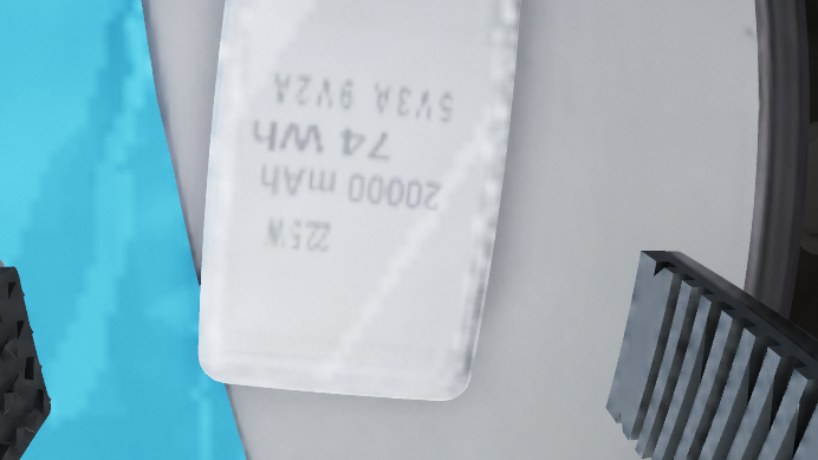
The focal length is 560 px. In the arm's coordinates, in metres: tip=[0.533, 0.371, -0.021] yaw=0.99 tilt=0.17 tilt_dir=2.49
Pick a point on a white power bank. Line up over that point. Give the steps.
White power bank: pixel (395, 260)
Going straight down, the gripper lands at: (327, 257)
Offset right in the picture ~ 0.015 m
Offset up in the picture ~ -0.001 m
Picture right, in the arm's axes = (cos(yaw), sin(yaw)) = (cos(0.99), sin(0.99)) = (0.549, 0.836)
Picture up, in the arm's axes = (-sin(yaw), cos(yaw)) = (-0.836, 0.549)
Move = offset right * picture right + offset up * picture up = 0.015 * (0.549, 0.836) + (-0.001) * (-0.836, 0.549) = (0.009, 0.012) m
New position = tip + move = (0.533, 0.371) + (0.009, 0.012) = (0.542, 0.383) m
Length of the move = sqrt(0.009**2 + 0.012**2) = 0.015 m
Already lined up (within 0.02 m)? 0.015 < 0.02, so yes
